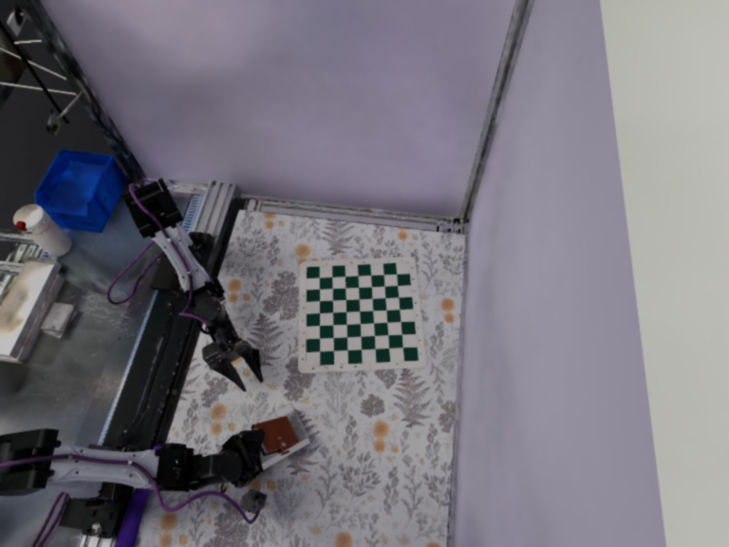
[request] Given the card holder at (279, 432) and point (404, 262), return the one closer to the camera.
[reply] The card holder at (279, 432)
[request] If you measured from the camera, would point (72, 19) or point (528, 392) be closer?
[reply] Point (528, 392)
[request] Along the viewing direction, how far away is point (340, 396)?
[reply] Approx. 1.31m
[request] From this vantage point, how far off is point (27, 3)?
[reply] Approx. 1.13m
